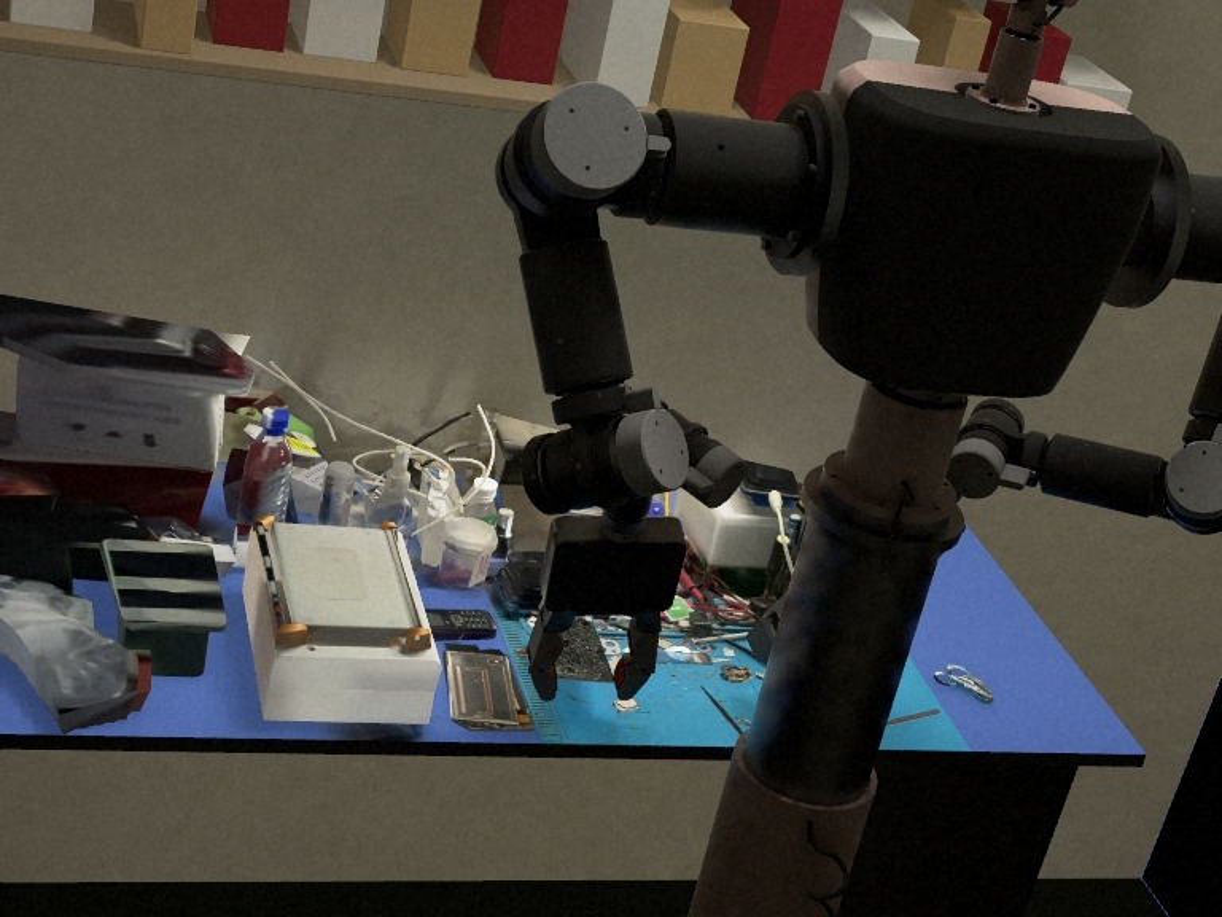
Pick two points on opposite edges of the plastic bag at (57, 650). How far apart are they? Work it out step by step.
Actual size ≈ 9.2 cm
Edge pixels: (25, 676), (93, 623)
Size in pixels = √((93 - 25)² + (676 - 623)²) = 86 px
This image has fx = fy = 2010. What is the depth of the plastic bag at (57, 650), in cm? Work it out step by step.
Distance = focal length · actual size / size in pixels = 2010 · 9.2 / 86 = 215.0 cm
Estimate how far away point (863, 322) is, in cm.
182.0
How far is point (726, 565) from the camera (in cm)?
266.6
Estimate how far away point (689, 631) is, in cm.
259.0
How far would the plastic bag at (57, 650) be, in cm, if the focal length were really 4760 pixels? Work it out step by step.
Distance = focal length · actual size / size in pixels = 4760 · 9.2 / 86 = 509.2 cm
